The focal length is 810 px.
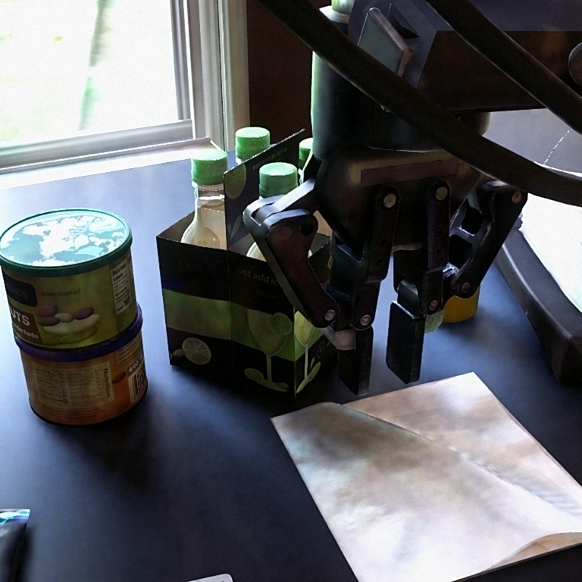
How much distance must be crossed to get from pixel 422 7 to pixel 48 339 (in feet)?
1.20

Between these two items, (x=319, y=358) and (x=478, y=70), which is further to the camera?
(x=319, y=358)

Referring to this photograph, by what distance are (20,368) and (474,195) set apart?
39.6 centimetres

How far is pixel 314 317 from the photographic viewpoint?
13.80 inches

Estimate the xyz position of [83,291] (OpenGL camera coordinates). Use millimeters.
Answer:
(-130, 0, -508)

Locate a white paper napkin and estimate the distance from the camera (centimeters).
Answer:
(448, 517), 48.4 centimeters

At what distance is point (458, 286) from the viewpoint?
14.94 inches

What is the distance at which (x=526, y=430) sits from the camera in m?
0.56

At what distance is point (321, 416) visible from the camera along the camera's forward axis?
1.840ft

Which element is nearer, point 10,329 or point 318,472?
point 318,472

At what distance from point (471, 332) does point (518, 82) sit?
0.55m

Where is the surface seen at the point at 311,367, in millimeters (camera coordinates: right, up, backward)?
(15, -56, -597)

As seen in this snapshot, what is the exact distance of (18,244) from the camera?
0.52 metres

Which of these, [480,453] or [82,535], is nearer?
[82,535]

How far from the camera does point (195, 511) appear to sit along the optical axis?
0.49 meters

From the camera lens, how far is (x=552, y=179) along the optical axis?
0.14 meters

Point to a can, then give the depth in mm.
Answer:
[71,325], 517 mm

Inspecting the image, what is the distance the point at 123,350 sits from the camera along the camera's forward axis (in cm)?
54.8

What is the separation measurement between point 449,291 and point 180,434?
0.810 feet
